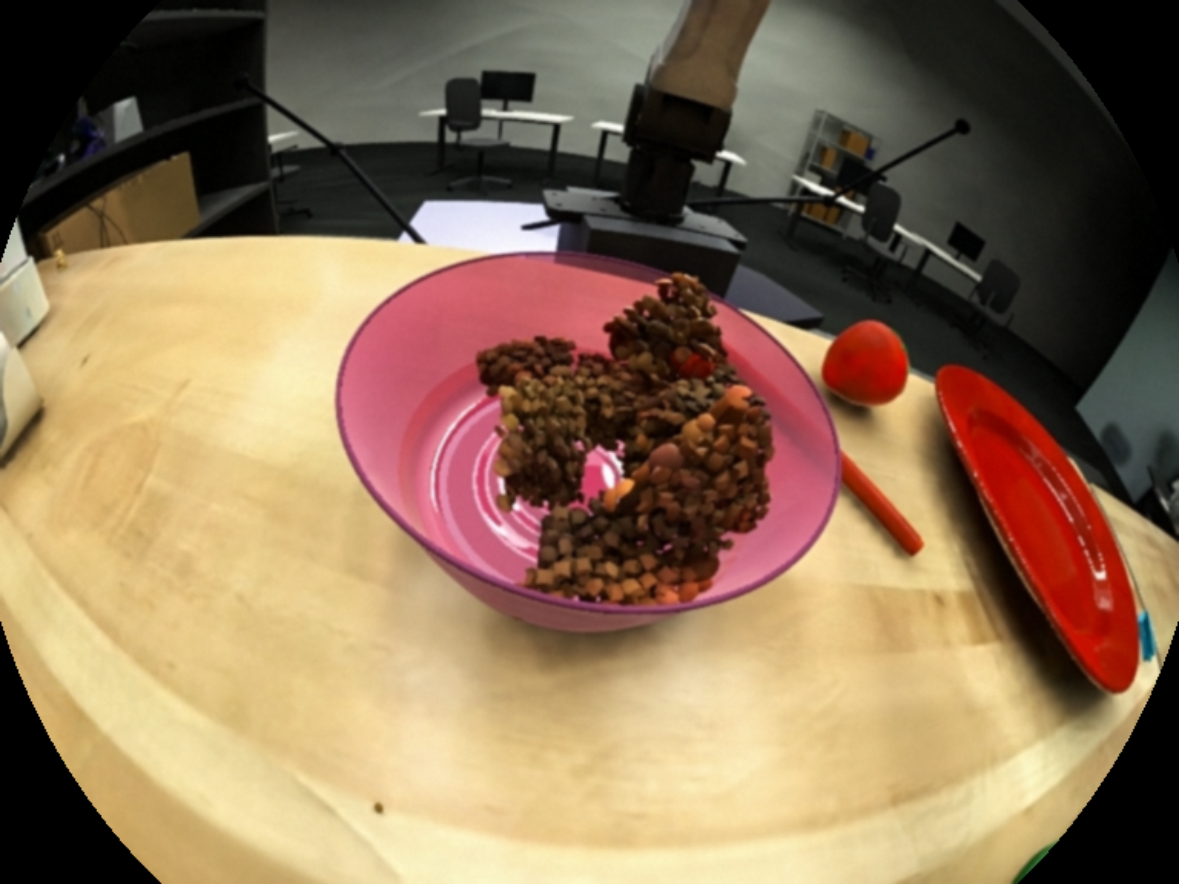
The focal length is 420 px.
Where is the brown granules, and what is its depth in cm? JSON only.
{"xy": [548, 421], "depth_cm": 9.7}
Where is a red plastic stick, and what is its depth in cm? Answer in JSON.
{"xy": [886, 516], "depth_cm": 13.5}
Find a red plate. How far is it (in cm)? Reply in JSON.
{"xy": [1043, 514], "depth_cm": 16.6}
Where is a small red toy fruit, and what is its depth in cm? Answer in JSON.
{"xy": [871, 375], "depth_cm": 16.9}
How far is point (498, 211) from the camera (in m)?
0.801
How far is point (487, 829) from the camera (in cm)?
6.1
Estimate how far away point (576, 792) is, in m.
0.070
